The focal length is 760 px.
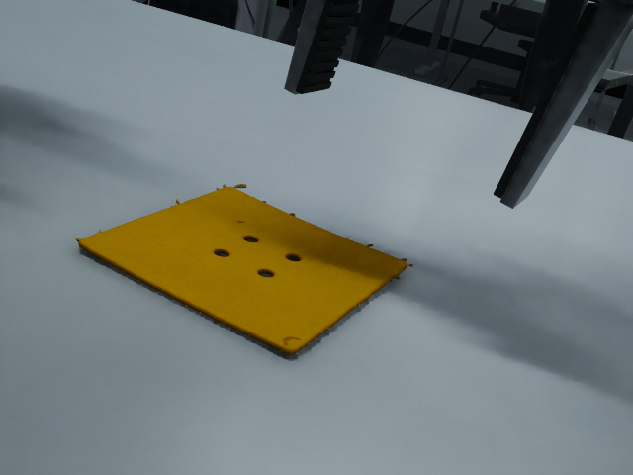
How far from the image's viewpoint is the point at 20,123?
37.8cm

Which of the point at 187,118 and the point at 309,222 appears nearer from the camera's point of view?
the point at 309,222

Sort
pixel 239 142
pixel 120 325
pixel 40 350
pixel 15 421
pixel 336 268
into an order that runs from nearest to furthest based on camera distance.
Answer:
pixel 15 421 → pixel 40 350 → pixel 120 325 → pixel 336 268 → pixel 239 142

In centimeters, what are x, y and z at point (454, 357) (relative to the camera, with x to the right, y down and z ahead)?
(4.7, 4.1, 25.8)

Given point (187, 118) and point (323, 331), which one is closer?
point (323, 331)

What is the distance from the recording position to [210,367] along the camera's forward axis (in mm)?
223

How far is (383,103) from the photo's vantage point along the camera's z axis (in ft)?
1.94

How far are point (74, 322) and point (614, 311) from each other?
0.22 meters

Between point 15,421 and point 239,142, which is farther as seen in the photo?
point 239,142

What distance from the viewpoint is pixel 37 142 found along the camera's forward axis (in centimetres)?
35.9

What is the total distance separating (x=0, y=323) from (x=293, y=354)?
0.288 feet

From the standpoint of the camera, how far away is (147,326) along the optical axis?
0.24 m

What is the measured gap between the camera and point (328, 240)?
0.32 meters

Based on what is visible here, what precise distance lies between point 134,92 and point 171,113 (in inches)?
1.57

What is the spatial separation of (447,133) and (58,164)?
29.8 centimetres

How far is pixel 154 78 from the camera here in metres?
0.51

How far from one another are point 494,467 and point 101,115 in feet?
0.97

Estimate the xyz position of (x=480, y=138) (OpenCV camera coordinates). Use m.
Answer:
(0.120, -0.073, 0.554)

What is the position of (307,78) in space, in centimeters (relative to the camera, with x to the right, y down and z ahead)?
(-0.3, -5.5, 26.2)

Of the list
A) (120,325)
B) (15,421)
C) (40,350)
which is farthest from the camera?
(120,325)

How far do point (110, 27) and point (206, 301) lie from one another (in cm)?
45.2

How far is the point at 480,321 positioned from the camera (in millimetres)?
287

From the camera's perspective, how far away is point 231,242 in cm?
29.7
